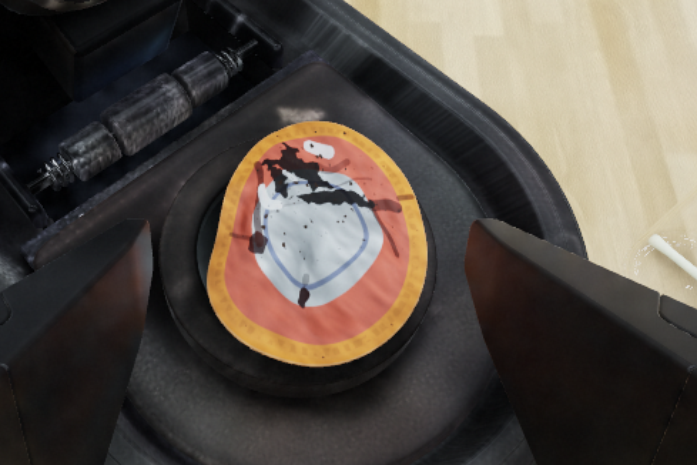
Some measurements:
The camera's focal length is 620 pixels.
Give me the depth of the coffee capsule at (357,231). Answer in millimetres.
125
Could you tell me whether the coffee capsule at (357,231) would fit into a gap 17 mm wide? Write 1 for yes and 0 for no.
0
